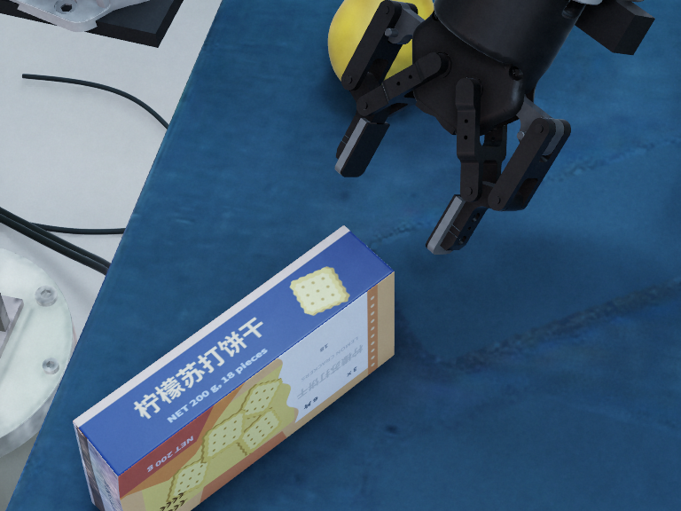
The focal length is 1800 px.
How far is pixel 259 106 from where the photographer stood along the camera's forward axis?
1.262 meters

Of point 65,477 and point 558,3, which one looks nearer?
point 558,3

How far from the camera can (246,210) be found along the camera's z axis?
3.956 ft

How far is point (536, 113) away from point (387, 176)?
240 millimetres

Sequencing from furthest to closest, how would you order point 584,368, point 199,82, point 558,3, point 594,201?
point 199,82, point 594,201, point 584,368, point 558,3

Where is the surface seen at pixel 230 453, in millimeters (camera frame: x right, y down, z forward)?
(-65, 116, 1057)

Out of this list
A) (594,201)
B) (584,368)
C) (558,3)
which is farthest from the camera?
(594,201)

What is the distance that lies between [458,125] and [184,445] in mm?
237

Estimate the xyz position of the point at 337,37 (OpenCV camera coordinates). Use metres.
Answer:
(-0.002, -0.149, 1.228)

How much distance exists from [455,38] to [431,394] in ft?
0.753

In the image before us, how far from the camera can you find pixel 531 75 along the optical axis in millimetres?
994

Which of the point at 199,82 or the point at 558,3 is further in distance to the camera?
the point at 199,82

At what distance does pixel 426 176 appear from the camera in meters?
1.216

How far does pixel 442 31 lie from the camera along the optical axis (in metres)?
1.020

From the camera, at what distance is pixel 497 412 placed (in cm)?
110.2

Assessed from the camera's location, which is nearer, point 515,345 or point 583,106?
point 515,345

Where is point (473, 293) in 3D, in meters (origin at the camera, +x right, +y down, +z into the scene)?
(0.085, 0.024, 1.156)

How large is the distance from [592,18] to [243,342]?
27.4 cm

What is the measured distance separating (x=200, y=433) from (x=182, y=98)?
332 mm

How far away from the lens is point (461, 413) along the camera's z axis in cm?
110.2

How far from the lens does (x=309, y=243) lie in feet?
3.894

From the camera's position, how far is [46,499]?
1080 millimetres

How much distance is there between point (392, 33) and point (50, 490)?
341 millimetres
